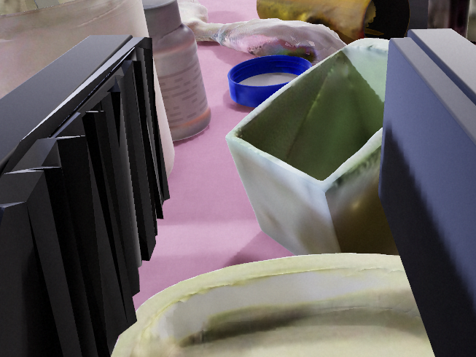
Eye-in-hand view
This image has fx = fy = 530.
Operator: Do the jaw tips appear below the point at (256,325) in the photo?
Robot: no
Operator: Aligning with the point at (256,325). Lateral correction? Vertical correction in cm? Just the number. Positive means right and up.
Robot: [-0.3, -6.2]
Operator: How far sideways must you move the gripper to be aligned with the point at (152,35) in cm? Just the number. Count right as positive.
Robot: -7.9
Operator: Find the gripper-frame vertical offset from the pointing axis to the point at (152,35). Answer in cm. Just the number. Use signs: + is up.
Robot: -5.3
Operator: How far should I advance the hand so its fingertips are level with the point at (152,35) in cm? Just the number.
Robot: 27.1
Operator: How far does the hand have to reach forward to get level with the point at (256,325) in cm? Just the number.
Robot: 2.1
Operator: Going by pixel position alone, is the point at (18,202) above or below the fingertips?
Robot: below
